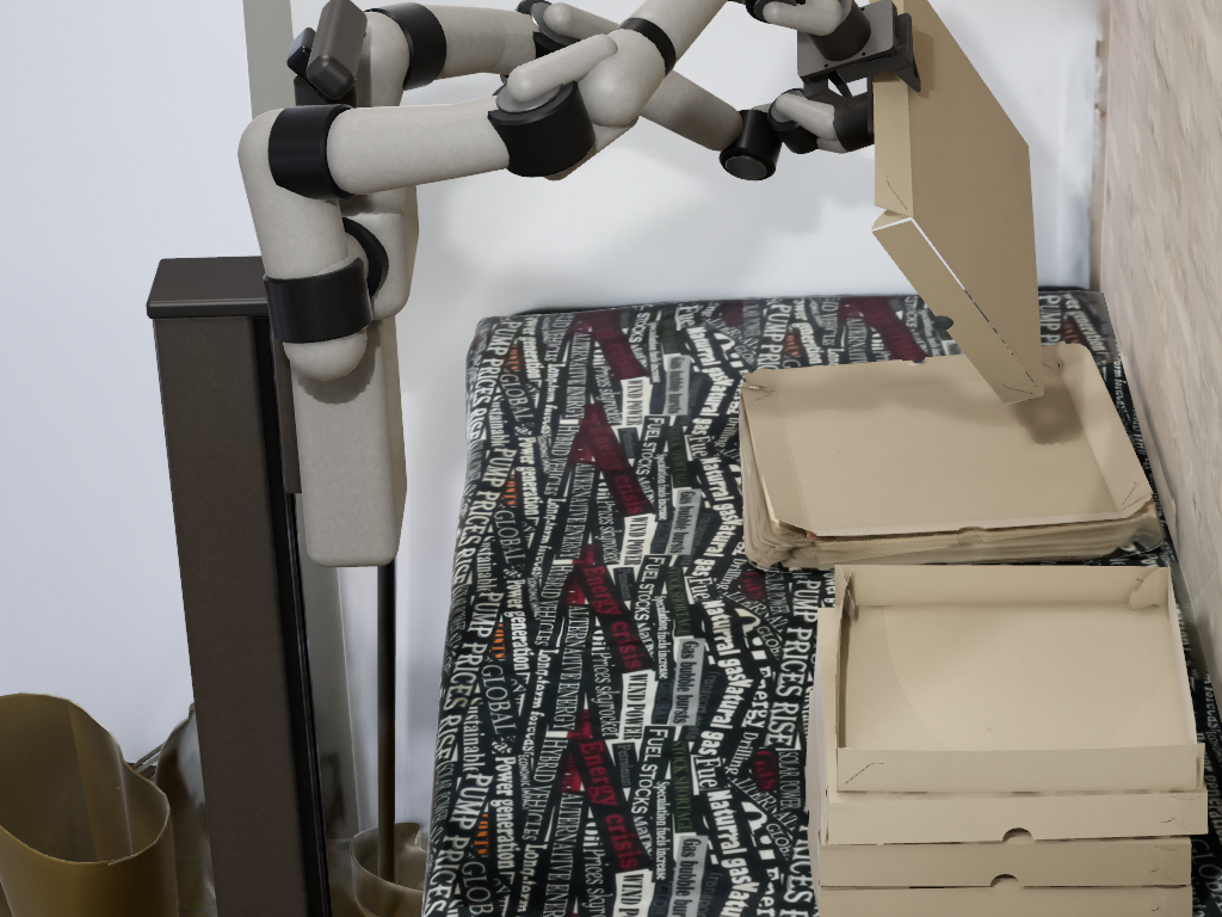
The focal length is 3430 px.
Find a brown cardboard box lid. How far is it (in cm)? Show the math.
Pixel: (988, 241)
Opposite edges: (939, 17), (960, 348)
Span in pixels = √((960 − 939)² + (348 − 17)²) = 332 px
Actual span ≈ 35.9 cm
Distance = focal length × actual span / span in pixels = 3430 × 35.9 / 332 = 370.9 cm
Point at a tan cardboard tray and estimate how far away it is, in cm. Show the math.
Pixel: (1032, 473)
Opposite edges: (759, 460), (1123, 426)
Span in pixels = √((1123 − 759)² + (460 − 426)²) = 366 px
Actual span ≈ 41.0 cm
Distance = focal length × actual span / span in pixels = 3430 × 41.0 / 366 = 384.2 cm
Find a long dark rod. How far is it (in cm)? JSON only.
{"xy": [378, 881], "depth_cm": 446.7}
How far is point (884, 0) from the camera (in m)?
3.353
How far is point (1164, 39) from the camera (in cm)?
368.1
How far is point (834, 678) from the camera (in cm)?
321.8
